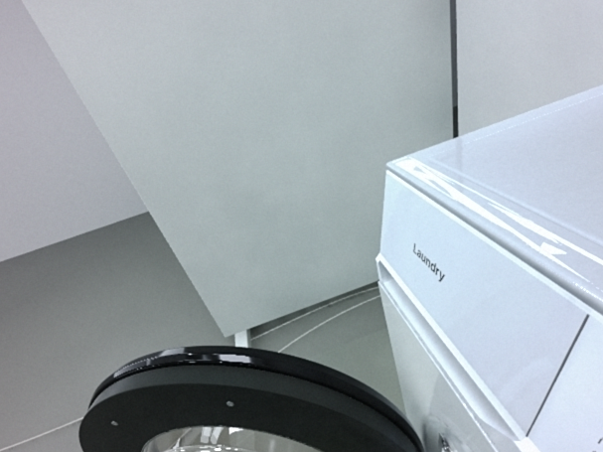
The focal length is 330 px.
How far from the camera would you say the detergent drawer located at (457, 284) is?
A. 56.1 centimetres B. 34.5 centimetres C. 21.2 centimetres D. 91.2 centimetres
C
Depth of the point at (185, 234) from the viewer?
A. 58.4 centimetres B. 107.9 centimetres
B
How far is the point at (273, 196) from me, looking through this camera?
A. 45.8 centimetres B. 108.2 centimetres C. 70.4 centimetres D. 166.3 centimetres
B
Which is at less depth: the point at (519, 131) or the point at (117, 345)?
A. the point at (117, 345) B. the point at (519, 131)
B
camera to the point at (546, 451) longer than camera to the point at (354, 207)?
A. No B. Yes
A
